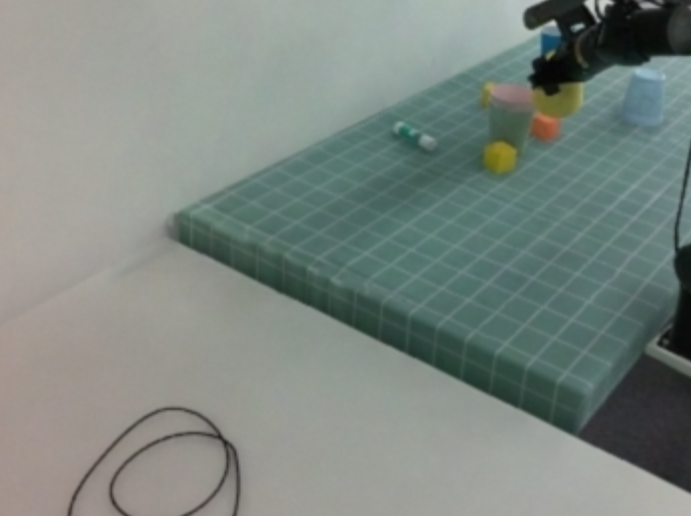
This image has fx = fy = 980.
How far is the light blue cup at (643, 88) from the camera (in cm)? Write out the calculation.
Actual span ≈ 10.1 cm
Edges: (640, 125), (645, 68)
Span in the image = sqrt((645 - 640)^2 + (125 - 68)^2) = 57 px
Depth = focal length * actual span / span in the image = 980 * 10.1 / 57 = 173.6 cm
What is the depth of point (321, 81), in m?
1.51
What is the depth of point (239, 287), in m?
1.25
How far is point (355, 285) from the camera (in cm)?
121.2
